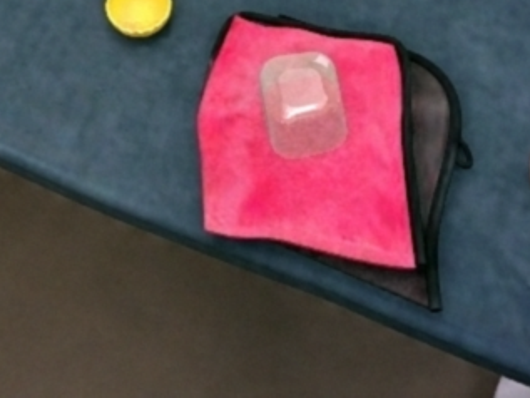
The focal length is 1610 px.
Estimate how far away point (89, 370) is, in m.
1.799
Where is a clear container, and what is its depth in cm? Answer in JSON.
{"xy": [308, 81], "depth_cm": 105.8}
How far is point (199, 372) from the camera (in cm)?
178.3
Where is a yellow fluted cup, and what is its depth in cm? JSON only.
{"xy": [142, 17], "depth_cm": 116.1}
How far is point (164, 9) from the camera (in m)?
1.155
